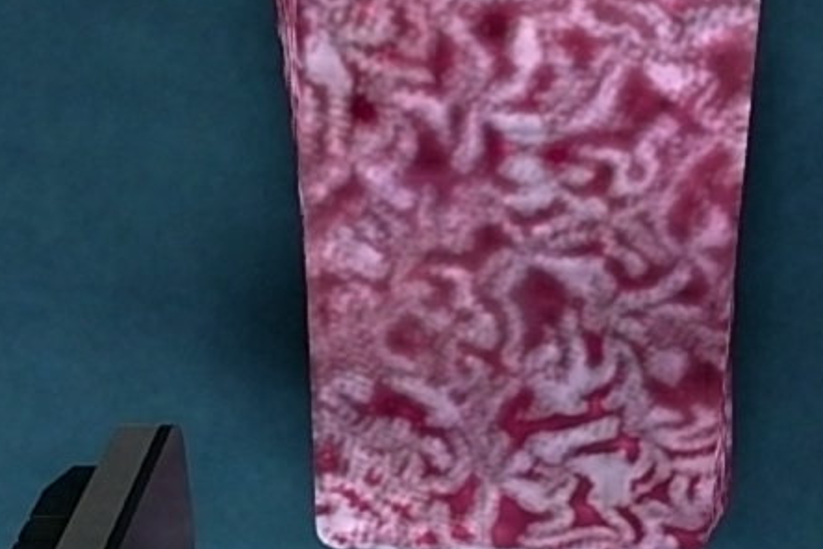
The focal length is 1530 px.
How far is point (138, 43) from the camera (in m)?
0.206
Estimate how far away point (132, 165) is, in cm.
21.4
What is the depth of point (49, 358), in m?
0.227
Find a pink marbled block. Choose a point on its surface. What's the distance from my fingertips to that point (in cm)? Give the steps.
Where the fingertips would meet: at (534, 461), depth ≈ 19.4 cm
Pink marbled block: at (453, 260), depth ≈ 20.2 cm
Forward = object depth - fingertip depth = 20.2 - 19.4 = 0.8 cm
Right of the fingertips ≈ -1.1 cm
Down from the fingertips ≈ -2.6 cm
Total distance = √(forward² + right² + down²) = √(0.8² + (-1.1)² + (-2.6)²) = 2.9 cm
